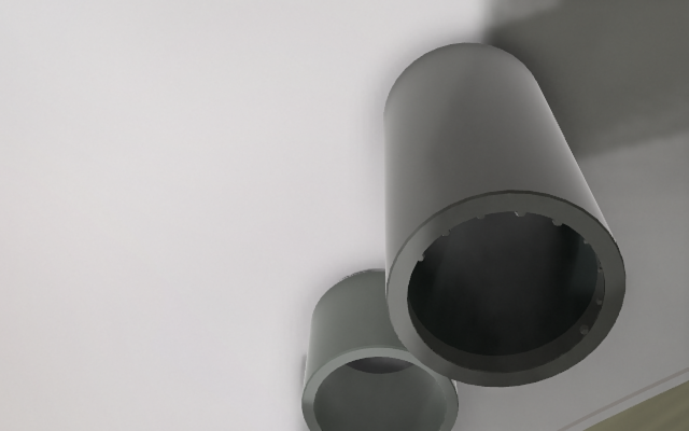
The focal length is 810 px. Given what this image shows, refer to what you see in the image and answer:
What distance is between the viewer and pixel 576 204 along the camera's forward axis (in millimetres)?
83

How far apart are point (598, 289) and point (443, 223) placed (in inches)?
0.80

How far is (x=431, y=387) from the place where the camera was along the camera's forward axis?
147 mm

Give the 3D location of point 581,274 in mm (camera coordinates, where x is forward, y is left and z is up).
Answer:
(96, -28, -7)

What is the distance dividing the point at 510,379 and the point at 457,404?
0.133ft

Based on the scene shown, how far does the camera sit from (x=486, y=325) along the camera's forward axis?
3.99 inches

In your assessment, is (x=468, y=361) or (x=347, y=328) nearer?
(x=468, y=361)

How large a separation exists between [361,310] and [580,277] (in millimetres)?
48

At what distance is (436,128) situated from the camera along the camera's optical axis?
0.331ft

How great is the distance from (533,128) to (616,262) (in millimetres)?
21

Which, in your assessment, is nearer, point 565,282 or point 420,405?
point 565,282

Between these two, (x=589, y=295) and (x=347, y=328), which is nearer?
(x=589, y=295)

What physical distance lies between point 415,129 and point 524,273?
24mm

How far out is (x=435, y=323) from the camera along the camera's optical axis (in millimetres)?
98

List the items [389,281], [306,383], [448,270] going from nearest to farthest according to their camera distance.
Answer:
[389,281], [448,270], [306,383]

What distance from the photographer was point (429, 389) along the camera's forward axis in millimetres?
147

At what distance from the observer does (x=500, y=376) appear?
0.094 metres

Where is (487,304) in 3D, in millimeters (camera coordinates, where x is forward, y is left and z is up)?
(105, -19, -12)

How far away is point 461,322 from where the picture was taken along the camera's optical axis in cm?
10.1

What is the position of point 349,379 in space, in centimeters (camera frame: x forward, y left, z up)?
(15.4, -0.1, -3.1)

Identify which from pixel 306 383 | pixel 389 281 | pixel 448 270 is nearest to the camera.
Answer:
pixel 389 281

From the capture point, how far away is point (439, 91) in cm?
11.1

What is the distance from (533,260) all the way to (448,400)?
1.36 inches
